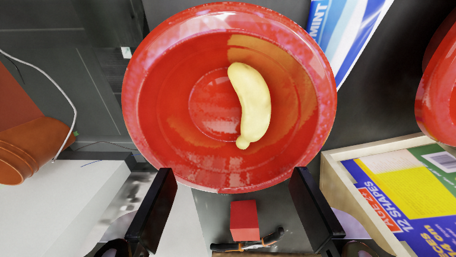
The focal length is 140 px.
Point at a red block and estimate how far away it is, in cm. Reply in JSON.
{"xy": [243, 222], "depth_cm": 23.7}
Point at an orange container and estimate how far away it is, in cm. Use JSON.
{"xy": [29, 156], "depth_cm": 85.6}
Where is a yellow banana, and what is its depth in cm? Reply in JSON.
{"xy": [244, 87], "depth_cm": 12.7}
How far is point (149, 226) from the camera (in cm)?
6.5
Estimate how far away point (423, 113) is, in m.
0.11
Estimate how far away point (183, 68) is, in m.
0.12
